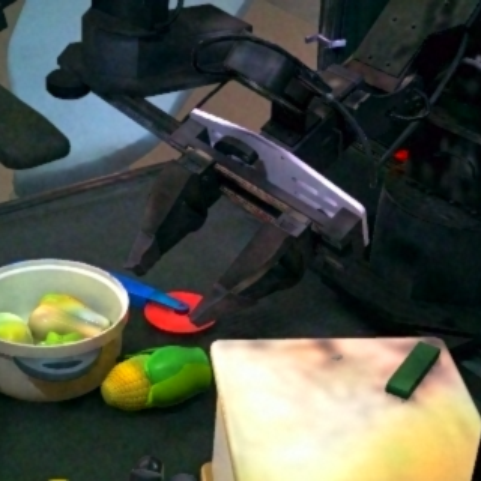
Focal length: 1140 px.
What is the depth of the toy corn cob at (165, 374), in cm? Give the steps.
Actual span: about 4.3 cm
Edges: (159, 347), (172, 405)
Span in pixels = sqrt((172 - 159)^2 + (405 - 347)^2) = 59 px
Depth = focal length * actual span / span in pixels = 1140 * 4.3 / 59 = 83.1 cm
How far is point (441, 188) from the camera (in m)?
0.950
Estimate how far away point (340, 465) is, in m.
0.622
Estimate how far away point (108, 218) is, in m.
1.064
